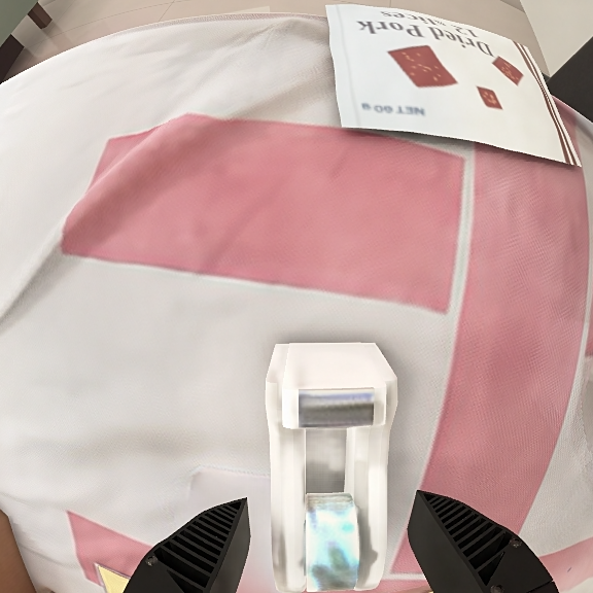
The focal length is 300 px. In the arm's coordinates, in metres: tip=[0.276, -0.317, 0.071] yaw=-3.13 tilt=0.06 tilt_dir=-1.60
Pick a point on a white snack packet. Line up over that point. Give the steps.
White snack packet: pixel (495, 106)
Where the gripper would land: (328, 498)
Offset right in the picture ≈ 0.102 m
Offset up in the picture ≈ 0.203 m
Picture right, in the arm's axes = (cos(yaw), sin(yaw)) = (cos(-3.13), sin(-3.13)) = (-1.000, -0.012)
Picture up, in the arm's axes = (-sin(yaw), cos(yaw)) = (0.012, -1.000)
Move = offset right * picture right + offset up * picture up = 0.102 * (-1.000, -0.012) + 0.203 * (0.012, -1.000) = (-0.100, -0.204) m
New position = tip + move = (0.276, -0.317) + (-0.100, -0.204) = (0.176, -0.521) m
Length of the move = sqrt((-0.100)^2 + (-0.204)^2) = 0.227 m
Lined up before moving (within 0.02 m)? 0.227 >= 0.02, so no
